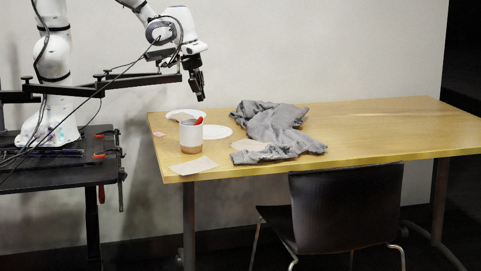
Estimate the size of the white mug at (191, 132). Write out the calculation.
Real size ~ 13.9 cm
Endpoints: (191, 119), (191, 154)
Apparent size = 154 - 119 = 35 px
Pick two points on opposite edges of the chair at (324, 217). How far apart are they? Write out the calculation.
Real size ~ 55.2 cm
Endpoints: (259, 217), (399, 217)
Apparent size = 399 - 259 = 140 px
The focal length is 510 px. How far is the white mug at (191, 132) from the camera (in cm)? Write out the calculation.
Distance = focal length * real size / apparent size = 510 * 13.9 / 35 = 202.5 cm
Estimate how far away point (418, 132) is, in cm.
220.1
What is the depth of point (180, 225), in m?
2.649
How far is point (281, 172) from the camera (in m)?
1.837
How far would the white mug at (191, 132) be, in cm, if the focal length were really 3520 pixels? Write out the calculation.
Distance = focal length * real size / apparent size = 3520 * 13.9 / 35 = 1397.9 cm
